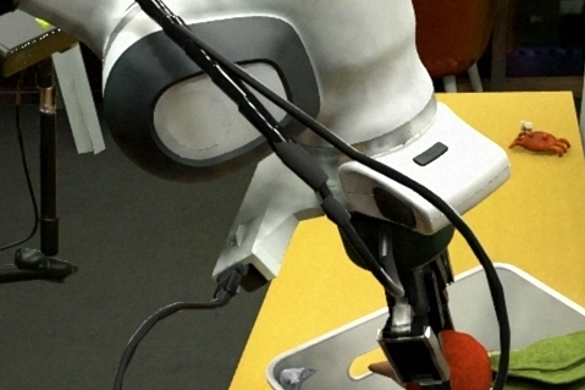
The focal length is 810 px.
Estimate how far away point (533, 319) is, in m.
0.825
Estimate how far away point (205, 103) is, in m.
0.410
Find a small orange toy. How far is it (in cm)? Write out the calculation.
Position in the image: (539, 144)
Opposite edges: (517, 135), (570, 144)
Apparent span = √((570 − 517)² + (144 − 135)²) = 54 px
Physical span ≈ 9.3 cm
Distance = focal length × physical span ÷ apparent span = 810 × 9.3 ÷ 54 = 139.5 cm
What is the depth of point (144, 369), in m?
2.171
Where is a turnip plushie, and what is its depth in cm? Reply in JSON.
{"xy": [539, 374], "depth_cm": 59.3}
